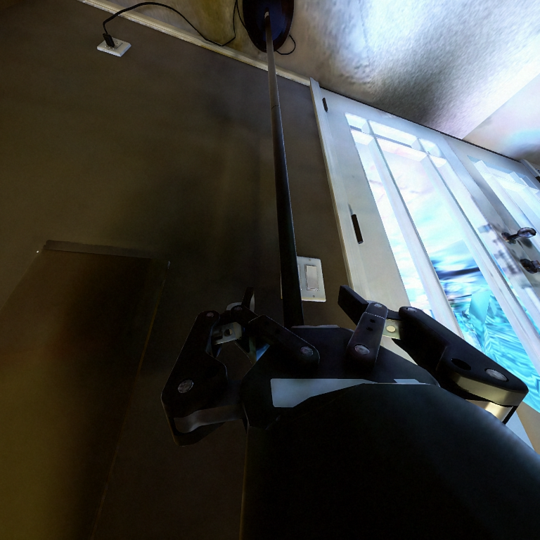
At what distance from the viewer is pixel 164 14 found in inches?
27.36

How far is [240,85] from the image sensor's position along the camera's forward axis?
0.680m

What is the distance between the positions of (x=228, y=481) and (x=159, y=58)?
125.5cm

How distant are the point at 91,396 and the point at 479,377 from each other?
39.6 cm

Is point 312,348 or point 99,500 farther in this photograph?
point 99,500

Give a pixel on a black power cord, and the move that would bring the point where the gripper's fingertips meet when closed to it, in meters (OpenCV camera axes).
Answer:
(109, 18), offset (-0.568, -0.867, 0.361)

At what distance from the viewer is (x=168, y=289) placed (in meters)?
0.310

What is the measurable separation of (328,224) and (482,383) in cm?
46.9

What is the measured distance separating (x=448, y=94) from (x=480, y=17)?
0.265 metres

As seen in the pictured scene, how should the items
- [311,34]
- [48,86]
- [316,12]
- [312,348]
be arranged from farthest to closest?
[311,34]
[316,12]
[48,86]
[312,348]

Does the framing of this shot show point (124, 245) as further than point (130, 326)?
Yes

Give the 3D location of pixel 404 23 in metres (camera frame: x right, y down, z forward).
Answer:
(0.609, -1.114, 0.714)

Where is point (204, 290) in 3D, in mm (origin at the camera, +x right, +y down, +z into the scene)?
(-134, 43, 325)

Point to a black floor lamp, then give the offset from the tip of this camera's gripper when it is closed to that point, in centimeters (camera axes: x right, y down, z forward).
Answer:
[272, 33], offset (-1.6, -109.2, 54.4)

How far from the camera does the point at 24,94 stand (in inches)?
15.93

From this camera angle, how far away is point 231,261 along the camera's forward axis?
363 mm

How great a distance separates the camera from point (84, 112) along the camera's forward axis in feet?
1.404

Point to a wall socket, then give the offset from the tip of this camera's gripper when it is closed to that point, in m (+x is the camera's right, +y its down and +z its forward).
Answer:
(119, 44), offset (-0.575, -0.839, 0.403)

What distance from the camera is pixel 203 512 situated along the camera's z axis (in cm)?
21.5

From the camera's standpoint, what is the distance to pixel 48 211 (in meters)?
0.313
